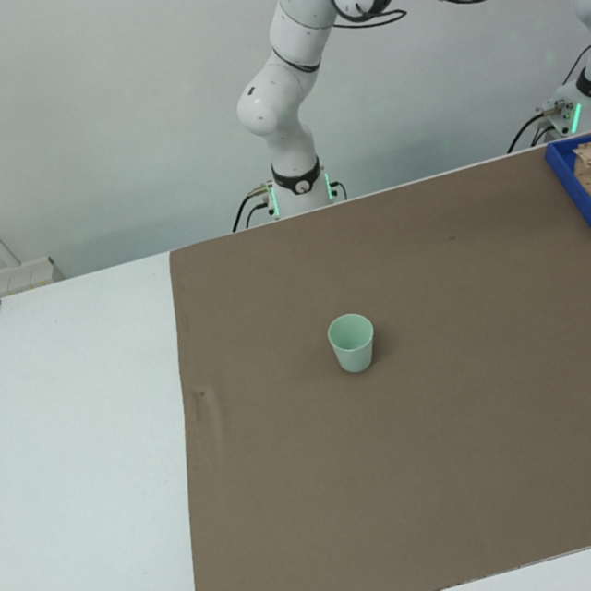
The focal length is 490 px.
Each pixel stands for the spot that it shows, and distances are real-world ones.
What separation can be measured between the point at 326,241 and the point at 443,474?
1.814 ft

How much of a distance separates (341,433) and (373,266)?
0.373 meters

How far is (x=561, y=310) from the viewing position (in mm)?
884

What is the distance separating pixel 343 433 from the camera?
2.656 ft

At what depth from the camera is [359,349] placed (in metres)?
0.808

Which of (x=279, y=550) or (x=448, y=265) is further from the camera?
(x=448, y=265)

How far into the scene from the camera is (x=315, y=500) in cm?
75.0

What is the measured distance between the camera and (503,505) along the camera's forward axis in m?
0.699

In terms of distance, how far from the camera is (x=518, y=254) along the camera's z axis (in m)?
0.983

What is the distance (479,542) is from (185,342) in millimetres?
620

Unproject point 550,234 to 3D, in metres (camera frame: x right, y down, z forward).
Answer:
(0.519, -0.125, 1.002)

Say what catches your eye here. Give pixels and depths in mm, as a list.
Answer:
- green cup (348, 331): 882 mm

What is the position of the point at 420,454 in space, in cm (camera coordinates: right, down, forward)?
(19.4, 24.8, 76.6)

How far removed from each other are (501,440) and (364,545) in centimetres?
26.3

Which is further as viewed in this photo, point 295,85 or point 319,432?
point 295,85

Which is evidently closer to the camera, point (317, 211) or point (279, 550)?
point (279, 550)

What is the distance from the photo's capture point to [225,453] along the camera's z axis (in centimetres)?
82.1

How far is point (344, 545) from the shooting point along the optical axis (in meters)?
0.702
